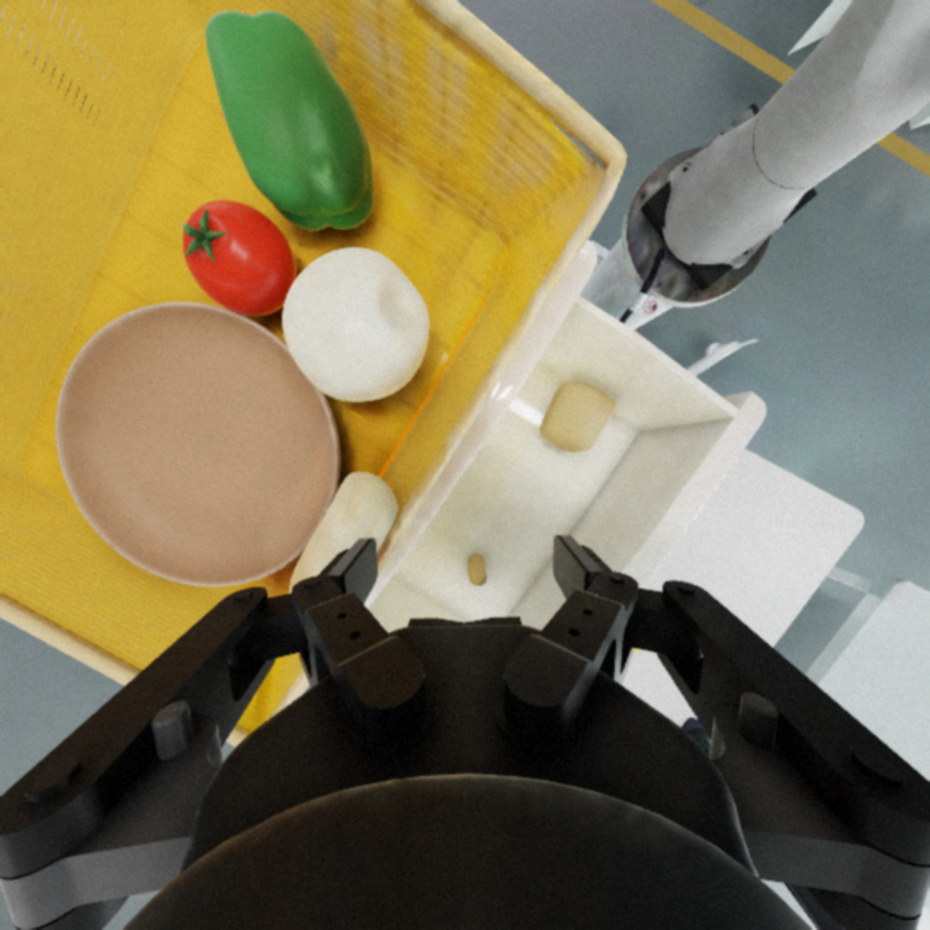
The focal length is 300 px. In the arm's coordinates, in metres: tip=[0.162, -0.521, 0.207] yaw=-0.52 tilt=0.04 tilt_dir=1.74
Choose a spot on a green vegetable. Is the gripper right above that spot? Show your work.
Green vegetable: pixel (304, 144)
Spot straight below the gripper: (469, 473)
Gap right in the picture ≈ -0.082 m
Gap up in the picture ≈ 0.208 m
Picture right, in the arm's axes = (cos(yaw), sin(yaw)) = (cos(-0.52), sin(-0.52)) = (0.868, -0.497)
Picture up, in the arm's axes = (-sin(yaw), cos(yaw)) = (0.497, 0.868)
Move = gap right × picture right + gap up × picture up = -0.082 × (0.868, -0.497) + 0.208 × (0.497, 0.868) = (0.032, 0.221) m
New position = tip + move = (0.162, -0.521) + (0.032, 0.221) = (0.194, -0.300) m
Length of the move = √(0.032² + 0.221²) = 0.223 m
Lined up (within 0.02 m)? 0.223 ≥ 0.02, so no
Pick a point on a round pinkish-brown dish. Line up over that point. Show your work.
Round pinkish-brown dish: pixel (166, 484)
Spot straight below the gripper: (469, 473)
Gap right in the picture ≈ -0.235 m
Gap up in the picture ≈ 0.020 m (measured in the arm's xy plane; from this camera angle, the point appears below the landing spot)
Picture right, in the arm's axes = (cos(yaw), sin(yaw)) = (cos(-0.52), sin(-0.52)) = (0.868, -0.497)
Picture up, in the arm's axes = (-sin(yaw), cos(yaw)) = (0.497, 0.868)
Move = gap right × picture right + gap up × picture up = -0.235 × (0.868, -0.497) + 0.020 × (0.497, 0.868) = (-0.194, 0.134) m
New position = tip + move = (0.162, -0.521) + (-0.194, 0.134) = (-0.032, -0.387) m
Length of the move = √((-0.194)² + 0.134²) = 0.236 m
Already lined up (within 0.02 m)? 0.236 ≥ 0.02, so no
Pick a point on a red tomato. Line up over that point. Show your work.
Red tomato: pixel (231, 234)
Spot straight below the gripper: (469, 473)
Gap right in the picture ≈ -0.127 m
Gap up in the picture ≈ 0.168 m
Picture right, in the arm's axes = (cos(yaw), sin(yaw)) = (cos(-0.52), sin(-0.52)) = (0.868, -0.497)
Picture up, in the arm's axes = (-sin(yaw), cos(yaw)) = (0.497, 0.868)
Move = gap right × picture right + gap up × picture up = -0.127 × (0.868, -0.497) + 0.168 × (0.497, 0.868) = (-0.027, 0.209) m
New position = tip + move = (0.162, -0.521) + (-0.027, 0.209) = (0.135, -0.312) m
Length of the move = √((-0.027)² + 0.209²) = 0.211 m
Already lined up (within 0.02 m)? 0.211 ≥ 0.02, so no
